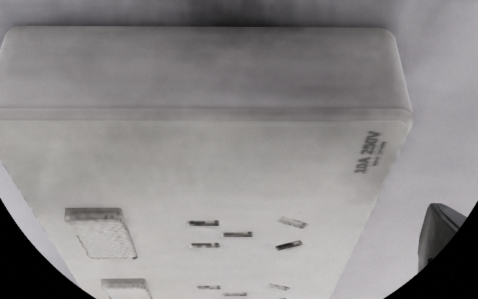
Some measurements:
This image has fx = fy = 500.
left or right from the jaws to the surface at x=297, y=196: right
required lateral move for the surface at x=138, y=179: left
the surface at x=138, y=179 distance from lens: 4 in
